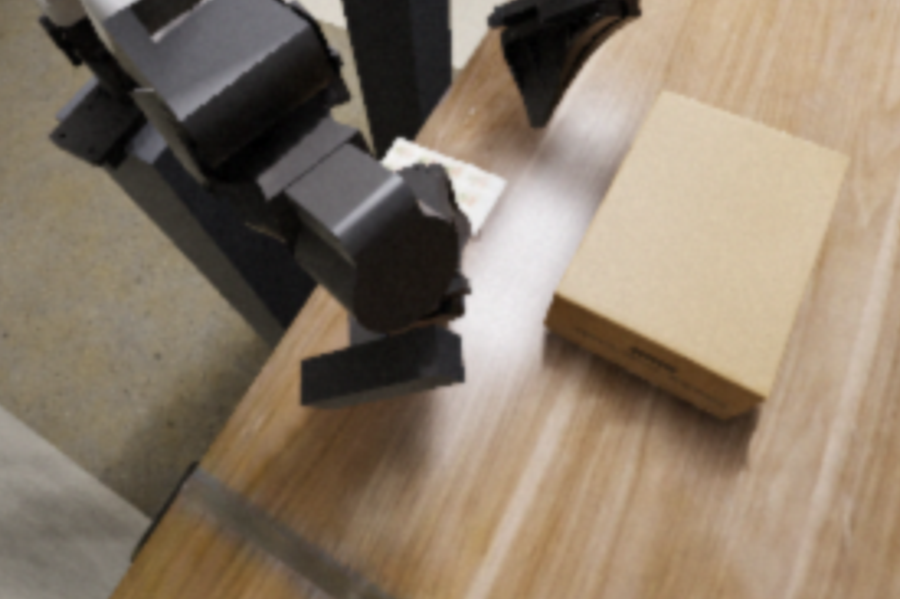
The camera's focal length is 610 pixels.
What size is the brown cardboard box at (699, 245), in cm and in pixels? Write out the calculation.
True size: about 21.7 cm
Opposite edges: (648, 381), (747, 118)
Size in the image = sqrt((747 - 648)^2 + (381 - 118)^2) = 281 px
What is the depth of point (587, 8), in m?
0.449
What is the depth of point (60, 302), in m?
1.533
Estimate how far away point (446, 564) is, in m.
0.417
